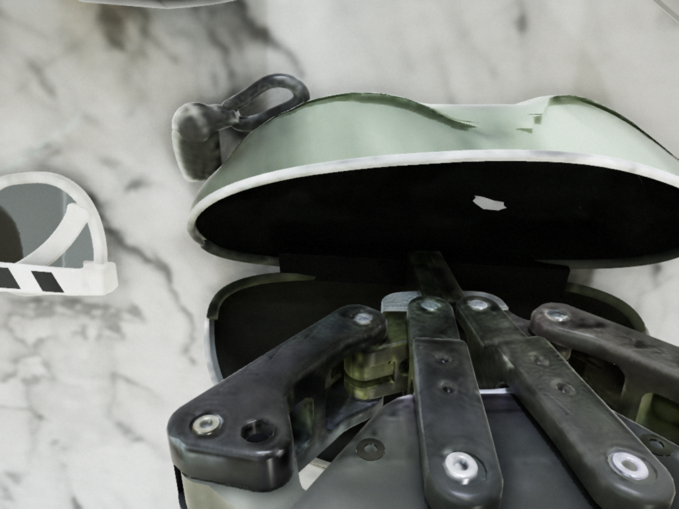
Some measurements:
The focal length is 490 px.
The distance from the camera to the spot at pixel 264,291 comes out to 17.9cm.
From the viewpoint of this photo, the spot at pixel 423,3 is 15.8cm away.
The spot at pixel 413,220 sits 17.7cm from the camera.
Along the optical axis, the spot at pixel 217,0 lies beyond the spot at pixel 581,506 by 4.7cm.
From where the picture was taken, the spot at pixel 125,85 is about 16.4cm away.
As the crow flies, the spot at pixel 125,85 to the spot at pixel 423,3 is 10.1cm.
